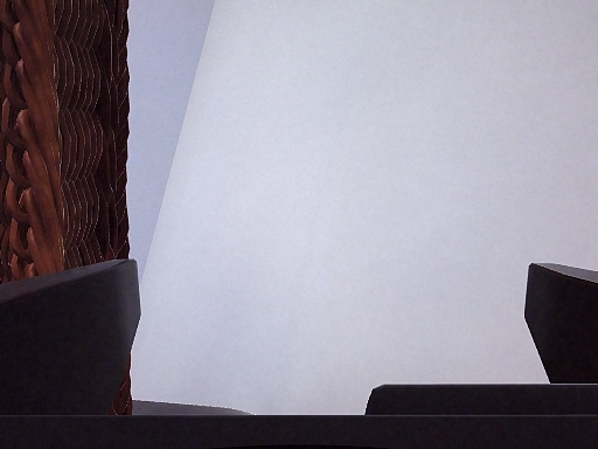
Q1. The point at (76,53) is how far from the camera, in millimetres? Answer in a sentence.
A1. Measured from the camera, the point at (76,53) is 218 mm away.

Q2. fingertips—the point at (46,271) distance, in millimetres? Answer in a sentence.
A2. The gap between the jaw tips and the point at (46,271) is about 110 mm.

Q3. How much more forward travel do the fingers need to be level with the point at (57,88), in millimetres? Answer in a sentence.
A3. The fingertips would come level with the point at (57,88) after a forward move of 102 mm.

